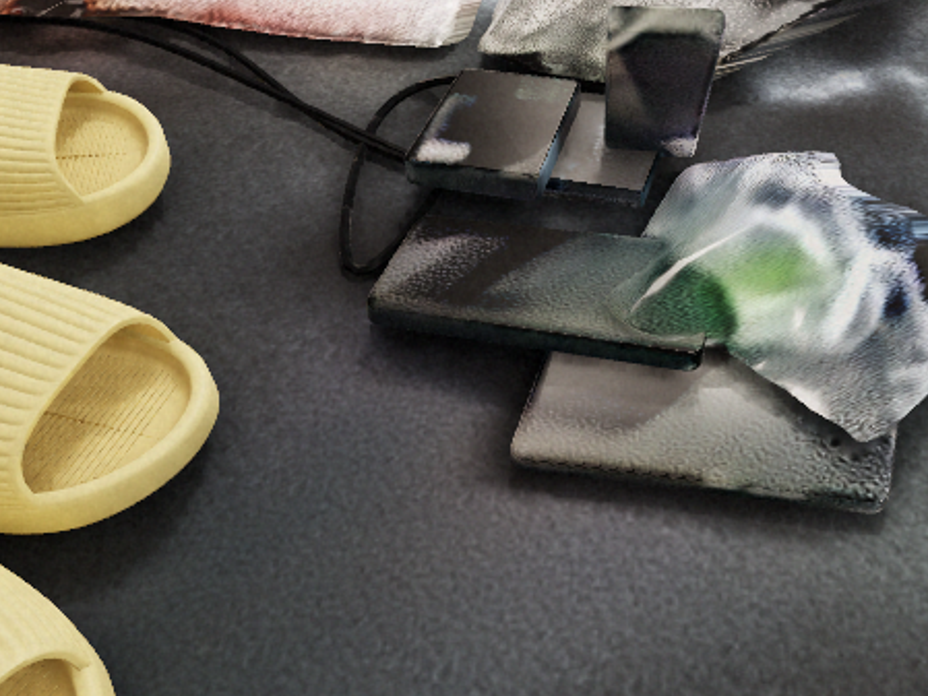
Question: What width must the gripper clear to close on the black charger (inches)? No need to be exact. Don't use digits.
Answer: Three inches.

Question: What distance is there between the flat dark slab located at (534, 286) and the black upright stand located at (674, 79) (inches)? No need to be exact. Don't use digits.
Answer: Five inches.

